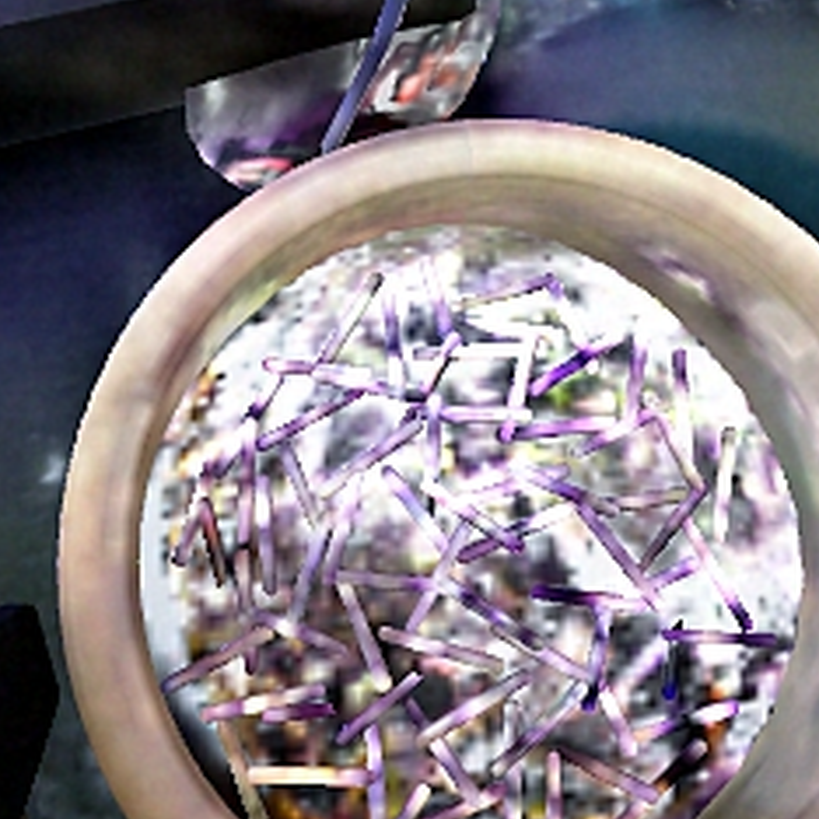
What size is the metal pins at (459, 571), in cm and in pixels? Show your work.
Real span ≈ 7.3 cm
Opposite edges: (227, 339), (699, 811)
Span in the image = √((699 - 227)² + (811 - 339)²) = 668 px
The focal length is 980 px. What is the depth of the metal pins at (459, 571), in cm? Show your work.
Depth = focal length · real span / span in the image = 980 · 7.3 / 668 = 10.7 cm
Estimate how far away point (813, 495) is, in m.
0.122
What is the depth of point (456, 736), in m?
0.100
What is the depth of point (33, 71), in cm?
11.6
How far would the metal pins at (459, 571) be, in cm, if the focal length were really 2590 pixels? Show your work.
Depth = focal length · real span / span in the image = 2590 · 7.3 / 668 = 28.3 cm
